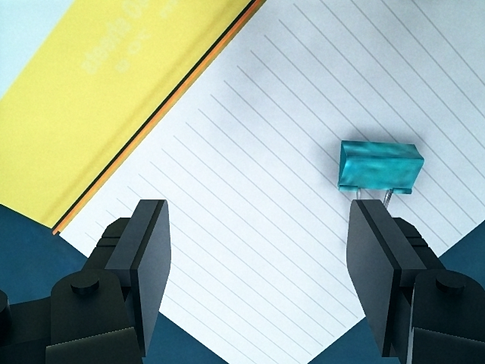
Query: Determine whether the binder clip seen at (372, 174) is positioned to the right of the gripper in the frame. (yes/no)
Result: yes
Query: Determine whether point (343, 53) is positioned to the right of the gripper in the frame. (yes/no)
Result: yes
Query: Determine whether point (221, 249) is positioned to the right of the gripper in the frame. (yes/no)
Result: no
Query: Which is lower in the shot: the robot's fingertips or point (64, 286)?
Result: point (64, 286)
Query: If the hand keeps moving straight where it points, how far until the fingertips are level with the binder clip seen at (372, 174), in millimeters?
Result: 73 millimeters
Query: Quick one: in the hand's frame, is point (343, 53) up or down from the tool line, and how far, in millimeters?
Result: 38 millimeters up
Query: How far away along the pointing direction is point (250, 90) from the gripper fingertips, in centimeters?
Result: 8.4 centimeters
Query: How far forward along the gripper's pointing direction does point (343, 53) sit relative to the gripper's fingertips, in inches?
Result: 3.3 inches
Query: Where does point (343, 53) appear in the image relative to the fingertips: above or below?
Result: above
